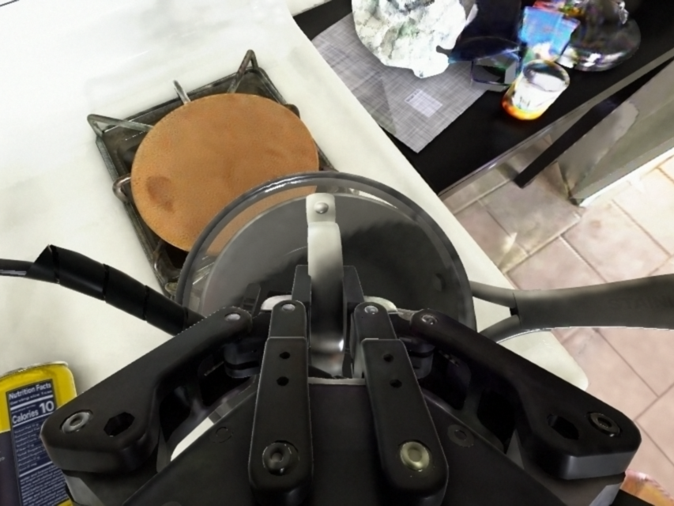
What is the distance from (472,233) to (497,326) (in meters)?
1.271

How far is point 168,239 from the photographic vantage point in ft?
0.890

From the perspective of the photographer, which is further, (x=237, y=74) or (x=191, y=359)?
(x=237, y=74)

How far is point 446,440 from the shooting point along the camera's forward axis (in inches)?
2.79

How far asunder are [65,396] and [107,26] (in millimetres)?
380

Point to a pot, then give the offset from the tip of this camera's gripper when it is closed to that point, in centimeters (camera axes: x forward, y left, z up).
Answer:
(615, 305), offset (2.5, -15.4, -1.3)

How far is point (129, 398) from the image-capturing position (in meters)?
0.071

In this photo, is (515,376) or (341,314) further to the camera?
(341,314)

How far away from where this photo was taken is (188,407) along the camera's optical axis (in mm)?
91

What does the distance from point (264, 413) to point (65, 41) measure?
0.462 metres

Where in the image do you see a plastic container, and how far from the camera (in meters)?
[507,63], 0.644 meters

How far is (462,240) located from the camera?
0.330 meters

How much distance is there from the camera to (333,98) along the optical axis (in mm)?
388

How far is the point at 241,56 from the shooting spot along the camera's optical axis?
411 mm

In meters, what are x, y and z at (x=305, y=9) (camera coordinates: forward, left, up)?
(0.699, 0.074, 0.534)

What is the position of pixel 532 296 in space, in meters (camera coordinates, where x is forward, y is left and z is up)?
(0.195, -0.111, -0.025)

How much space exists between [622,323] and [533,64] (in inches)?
22.98

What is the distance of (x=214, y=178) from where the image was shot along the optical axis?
295mm

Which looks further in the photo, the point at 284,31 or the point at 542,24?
the point at 542,24
